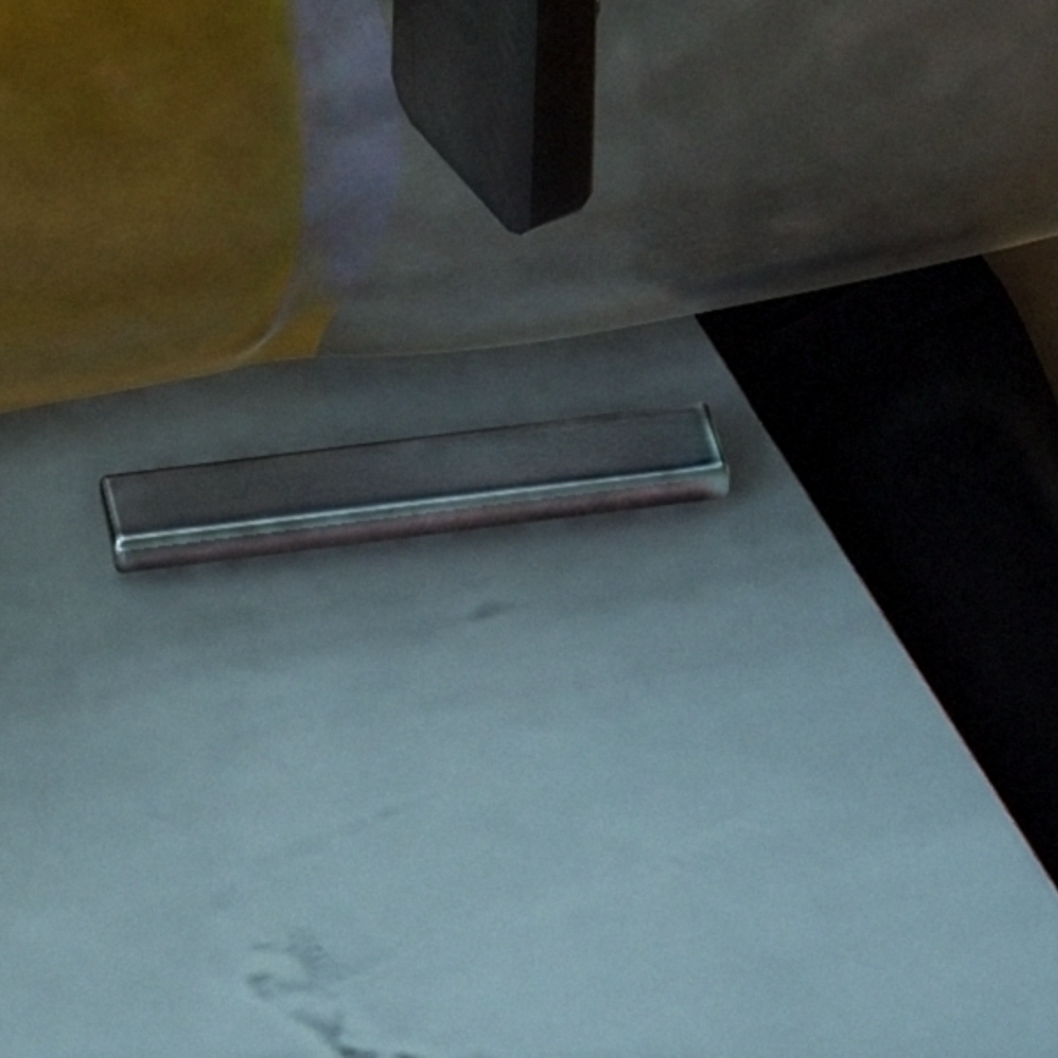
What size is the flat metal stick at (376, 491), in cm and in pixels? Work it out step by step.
Real span ≈ 5.9 cm
Edges: (105, 525), (721, 448)
Span in the image = √((721 - 105)² + (525 - 448)²) = 621 px
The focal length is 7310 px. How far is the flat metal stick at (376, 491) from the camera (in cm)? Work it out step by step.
Depth = focal length · real span / span in the image = 7310 · 5.9 / 621 = 69.5 cm
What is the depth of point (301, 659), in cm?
67.2
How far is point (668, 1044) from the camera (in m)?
0.64
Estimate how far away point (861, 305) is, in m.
0.72
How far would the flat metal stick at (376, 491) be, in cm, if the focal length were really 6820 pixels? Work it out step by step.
Depth = focal length · real span / span in the image = 6820 · 5.9 / 621 = 64.8 cm
